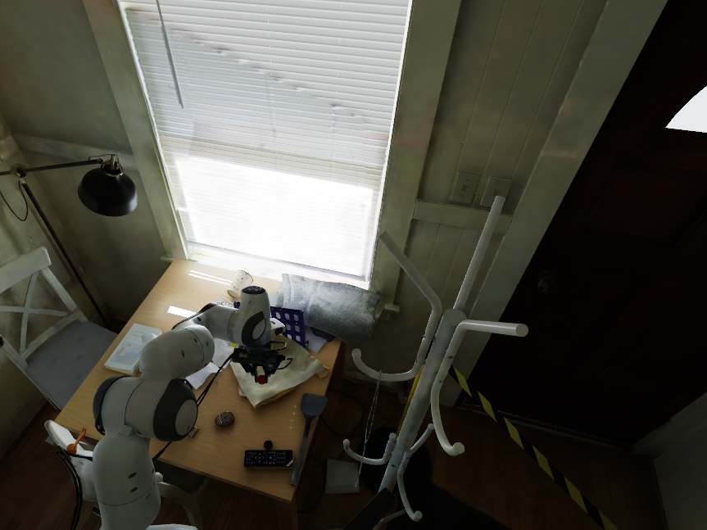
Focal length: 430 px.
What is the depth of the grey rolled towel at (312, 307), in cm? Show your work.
True size: about 43.1 cm
Opposite edges: (276, 299), (376, 321)
Size in pixels = sqrt((376 - 276)^2 + (321 - 299)^2) = 102 px
Depth = focal length * true size / size in pixels = 430 * 43.1 / 102 = 181.7 cm
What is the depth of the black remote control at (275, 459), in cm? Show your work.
True size: about 15.7 cm
Opposite edges: (244, 459), (292, 459)
Size in pixels = 292 - 244 = 48 px
Depth = focal length * true size / size in pixels = 430 * 15.7 / 48 = 140.6 cm
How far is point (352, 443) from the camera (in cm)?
222.5
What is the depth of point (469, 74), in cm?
117.9
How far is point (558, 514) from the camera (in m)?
1.987
